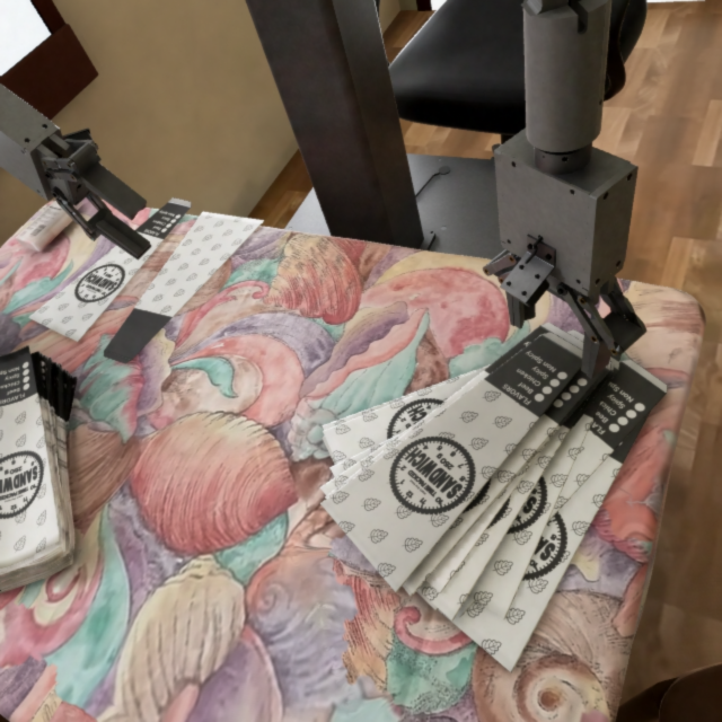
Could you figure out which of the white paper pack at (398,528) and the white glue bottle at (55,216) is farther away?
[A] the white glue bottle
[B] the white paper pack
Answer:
[A]
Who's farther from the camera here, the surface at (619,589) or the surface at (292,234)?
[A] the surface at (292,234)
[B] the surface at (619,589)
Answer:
[A]
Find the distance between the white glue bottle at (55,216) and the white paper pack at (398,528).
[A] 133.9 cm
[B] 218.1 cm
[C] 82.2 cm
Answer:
[C]
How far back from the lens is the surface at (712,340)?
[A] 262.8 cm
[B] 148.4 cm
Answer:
[B]
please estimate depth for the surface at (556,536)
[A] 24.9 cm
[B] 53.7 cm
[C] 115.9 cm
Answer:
[B]
